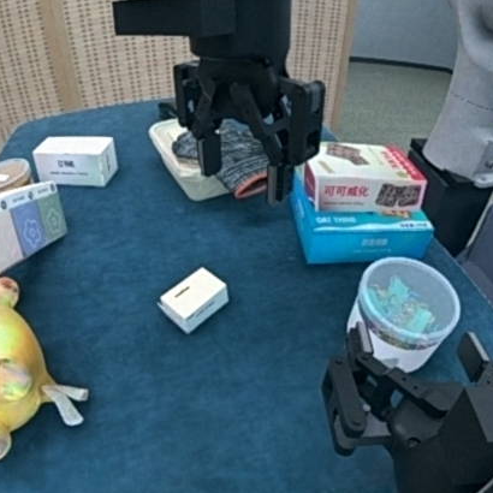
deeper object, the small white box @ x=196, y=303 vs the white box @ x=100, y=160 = the white box
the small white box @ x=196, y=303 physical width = 4.4 centimetres
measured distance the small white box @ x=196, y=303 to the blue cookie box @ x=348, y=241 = 18.8 centimetres
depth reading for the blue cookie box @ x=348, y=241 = 42.6 centimetres
